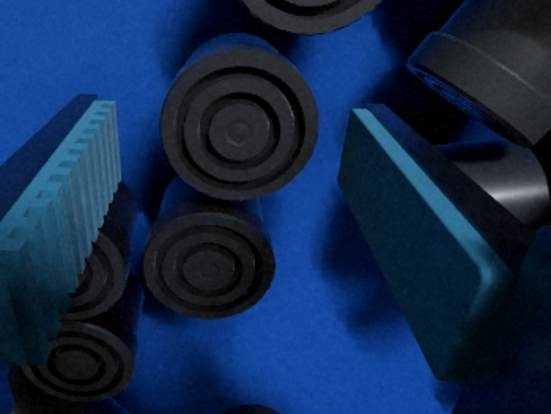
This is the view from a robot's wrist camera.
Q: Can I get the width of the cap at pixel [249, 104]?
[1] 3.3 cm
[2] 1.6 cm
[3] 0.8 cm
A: [1]
